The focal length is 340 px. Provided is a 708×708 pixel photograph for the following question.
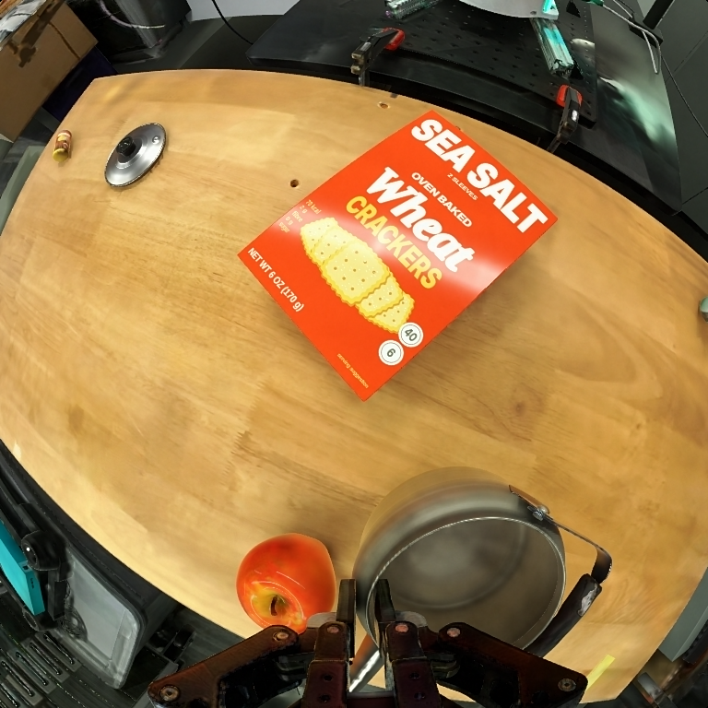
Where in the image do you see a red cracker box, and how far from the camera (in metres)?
(403, 240), 0.220 metres

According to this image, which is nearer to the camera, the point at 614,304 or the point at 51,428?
the point at 614,304

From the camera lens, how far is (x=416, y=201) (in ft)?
0.728

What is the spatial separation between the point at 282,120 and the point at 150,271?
0.209m

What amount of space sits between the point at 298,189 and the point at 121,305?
215mm

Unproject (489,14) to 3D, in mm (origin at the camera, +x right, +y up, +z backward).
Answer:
(193, 483, -289)

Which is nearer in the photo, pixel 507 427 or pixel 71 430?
pixel 507 427

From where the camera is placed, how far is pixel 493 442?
10.29 inches

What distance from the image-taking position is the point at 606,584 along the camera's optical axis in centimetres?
23.7

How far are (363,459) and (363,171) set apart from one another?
0.221 m

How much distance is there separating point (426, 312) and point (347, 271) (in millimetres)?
58

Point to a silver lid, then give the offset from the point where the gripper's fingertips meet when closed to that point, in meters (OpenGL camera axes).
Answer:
(124,163), offset (-0.274, 0.341, -0.158)

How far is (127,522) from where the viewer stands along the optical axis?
27.9cm

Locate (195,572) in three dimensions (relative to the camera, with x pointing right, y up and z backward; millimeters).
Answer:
(-157, -217, -270)

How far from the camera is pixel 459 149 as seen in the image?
8.78 inches

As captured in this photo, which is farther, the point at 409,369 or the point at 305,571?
the point at 409,369

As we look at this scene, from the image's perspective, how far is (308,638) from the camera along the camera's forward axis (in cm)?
9.7

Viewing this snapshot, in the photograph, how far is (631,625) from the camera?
225mm

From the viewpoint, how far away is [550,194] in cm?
27.4
